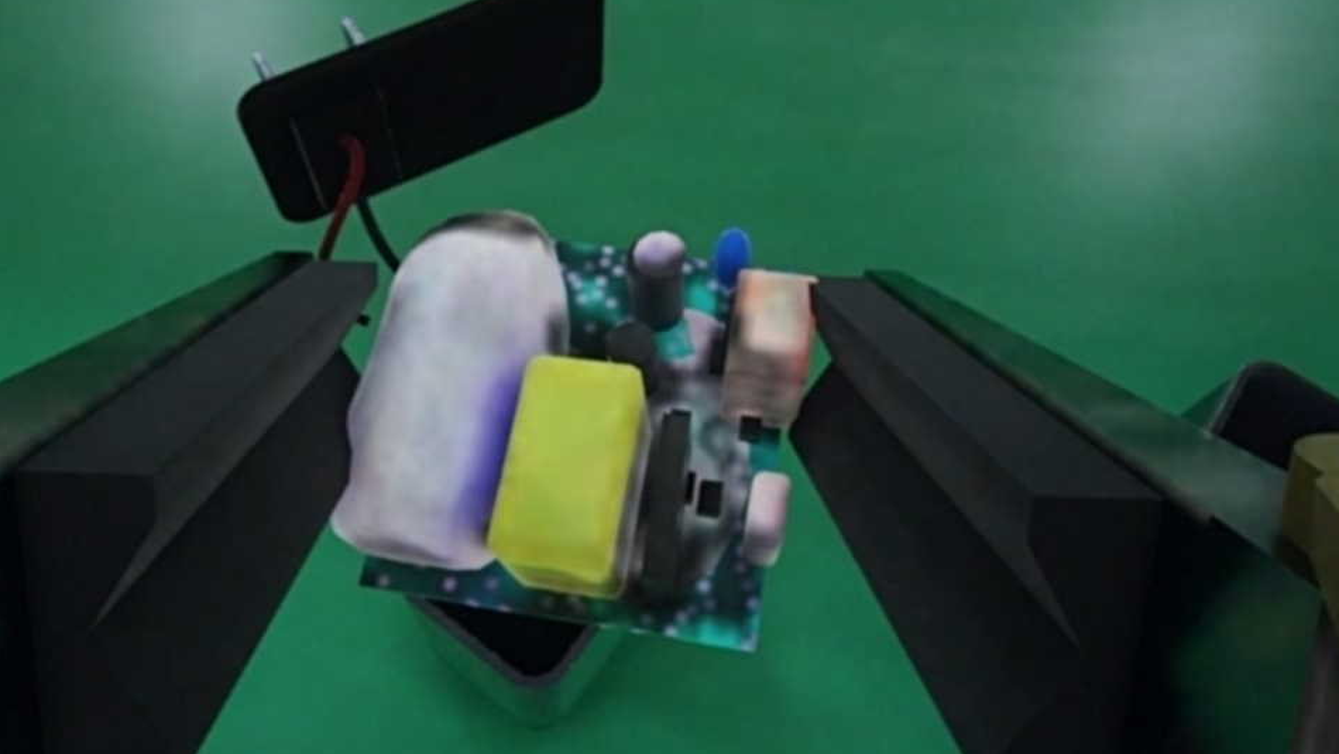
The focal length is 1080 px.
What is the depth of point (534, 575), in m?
0.114
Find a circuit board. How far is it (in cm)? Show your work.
Pixel: (487, 492)
Endpoints: (362, 375), (799, 273)
Apparent size = sqrt((799 - 362)**2 + (375 - 273)**2) = 449 px
True size ~ 5.0 cm
Distance from the camera = focal length * true size / apparent size = 1080 * 5.0 / 449 = 12.0 cm
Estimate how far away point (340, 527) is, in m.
0.113
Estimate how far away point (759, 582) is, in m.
0.123
